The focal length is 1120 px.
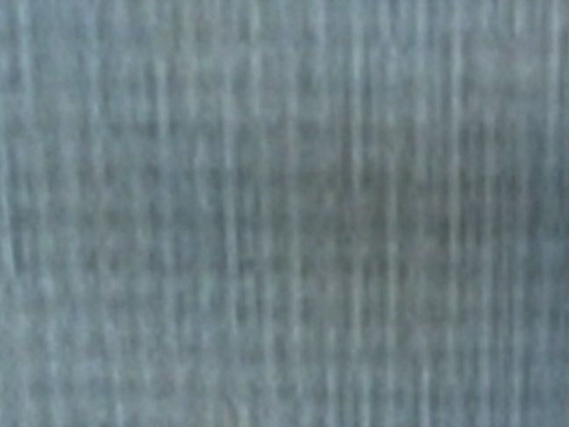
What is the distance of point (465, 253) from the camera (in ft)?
0.921

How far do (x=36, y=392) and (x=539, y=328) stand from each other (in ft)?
0.426

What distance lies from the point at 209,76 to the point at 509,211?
0.267ft

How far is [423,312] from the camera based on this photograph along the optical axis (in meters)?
0.284

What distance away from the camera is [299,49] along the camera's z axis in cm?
27.0

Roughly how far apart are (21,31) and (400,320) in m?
0.118

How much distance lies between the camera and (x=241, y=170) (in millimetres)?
276

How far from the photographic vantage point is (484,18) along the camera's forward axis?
26.9cm

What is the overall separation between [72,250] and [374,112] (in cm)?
8.2

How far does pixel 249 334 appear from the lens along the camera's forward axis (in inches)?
11.20

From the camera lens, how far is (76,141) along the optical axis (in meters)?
0.274

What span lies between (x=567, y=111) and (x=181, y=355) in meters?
0.114

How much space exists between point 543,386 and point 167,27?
131 millimetres

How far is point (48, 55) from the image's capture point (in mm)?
269

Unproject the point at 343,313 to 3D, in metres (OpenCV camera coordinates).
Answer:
(0.015, 0.025, 0.284)

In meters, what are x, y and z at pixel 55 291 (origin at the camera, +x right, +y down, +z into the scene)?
(-0.058, 0.020, 0.281)

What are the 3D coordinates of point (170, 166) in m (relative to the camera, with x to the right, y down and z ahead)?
(-0.028, -0.011, 0.275)

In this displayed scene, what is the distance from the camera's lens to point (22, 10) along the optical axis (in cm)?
26.7
